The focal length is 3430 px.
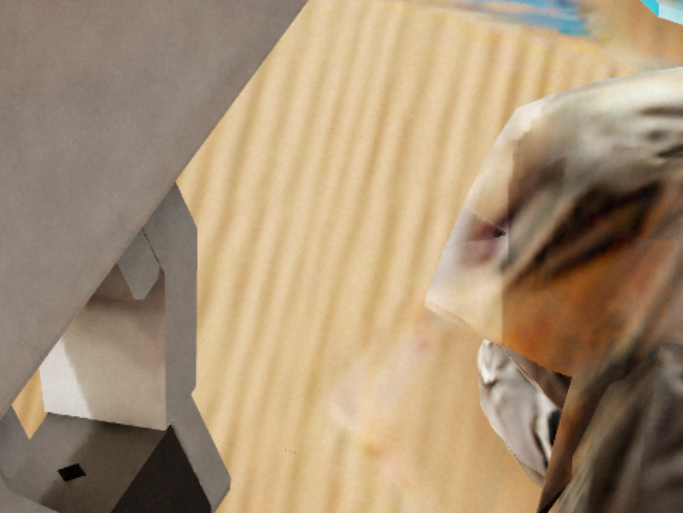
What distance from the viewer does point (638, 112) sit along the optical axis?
44.8cm

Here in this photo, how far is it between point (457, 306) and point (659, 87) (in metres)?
0.039

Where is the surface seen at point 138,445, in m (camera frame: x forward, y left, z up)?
(0.400, 0.024, -0.022)

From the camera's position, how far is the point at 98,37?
1.206ft

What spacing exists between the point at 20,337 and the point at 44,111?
2.4 cm

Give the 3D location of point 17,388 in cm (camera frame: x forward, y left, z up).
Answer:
(36.3, 3.4, -1.4)

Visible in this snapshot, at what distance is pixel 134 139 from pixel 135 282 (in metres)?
0.022

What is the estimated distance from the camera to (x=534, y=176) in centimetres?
45.1

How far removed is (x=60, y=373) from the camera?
40.7cm

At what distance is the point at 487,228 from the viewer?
45.6cm

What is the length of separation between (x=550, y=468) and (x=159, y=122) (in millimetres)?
81

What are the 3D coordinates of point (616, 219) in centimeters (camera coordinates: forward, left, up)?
(43.4, -3.5, 0.5)

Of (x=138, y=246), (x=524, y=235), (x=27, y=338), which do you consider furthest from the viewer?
(x=524, y=235)

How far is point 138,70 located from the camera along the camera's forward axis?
1.225 ft

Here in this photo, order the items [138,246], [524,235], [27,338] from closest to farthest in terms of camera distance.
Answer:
[27,338] < [138,246] < [524,235]

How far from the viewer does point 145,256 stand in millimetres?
391

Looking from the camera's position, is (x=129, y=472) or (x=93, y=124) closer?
(x=93, y=124)

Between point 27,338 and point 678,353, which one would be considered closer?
point 27,338

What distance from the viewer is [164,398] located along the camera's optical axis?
39.9cm

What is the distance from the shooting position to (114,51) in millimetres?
370

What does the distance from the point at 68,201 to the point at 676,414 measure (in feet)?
0.266

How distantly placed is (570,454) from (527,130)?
0.053m

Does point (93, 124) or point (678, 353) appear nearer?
point (93, 124)
